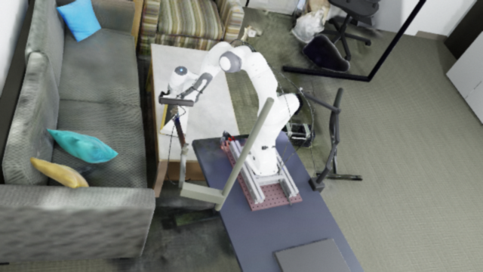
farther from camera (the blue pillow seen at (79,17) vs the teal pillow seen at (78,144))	the blue pillow
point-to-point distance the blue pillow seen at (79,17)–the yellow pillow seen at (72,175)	1.4 meters
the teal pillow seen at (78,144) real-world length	0.4 meters
